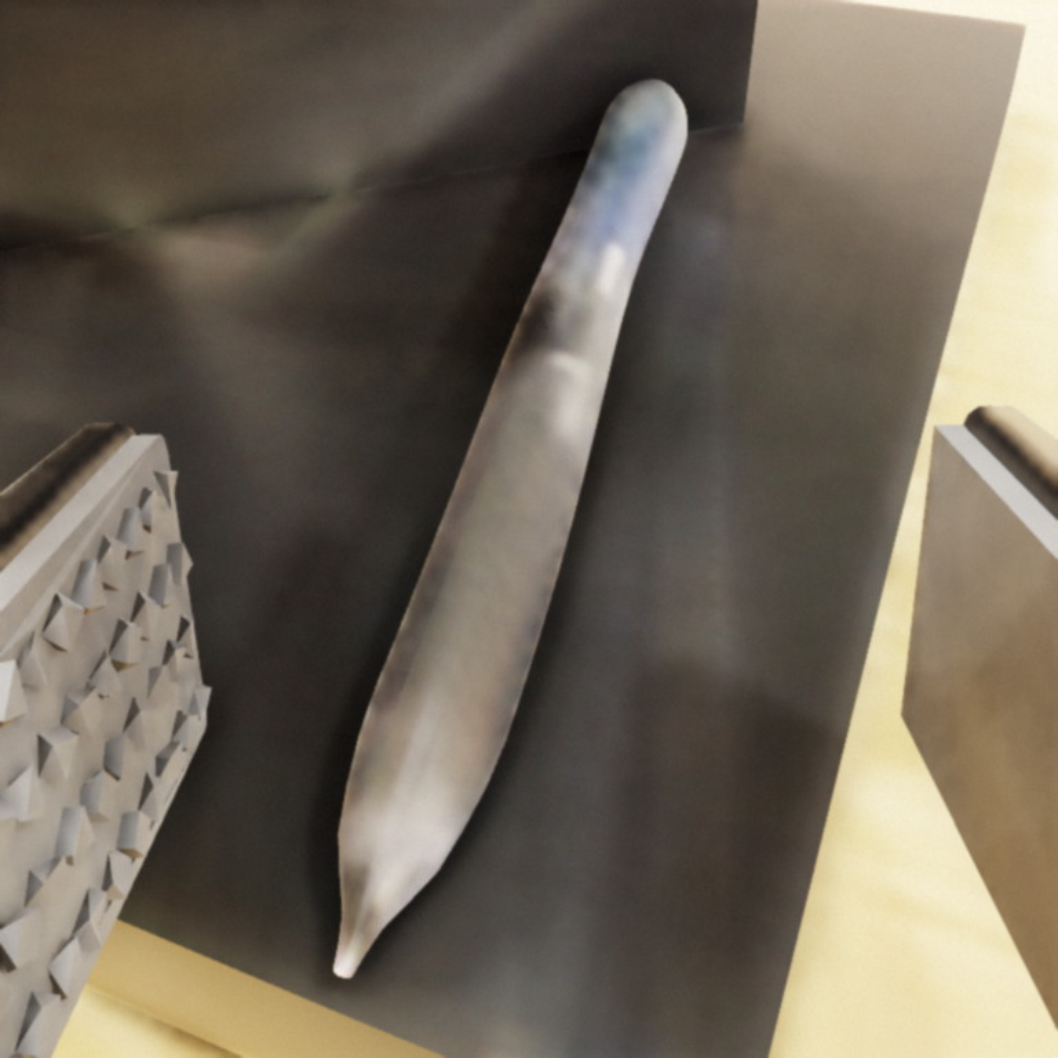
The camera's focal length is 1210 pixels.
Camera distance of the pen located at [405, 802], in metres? Estimated at 0.090 metres.
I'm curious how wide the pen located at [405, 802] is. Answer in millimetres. Around 12 millimetres across.
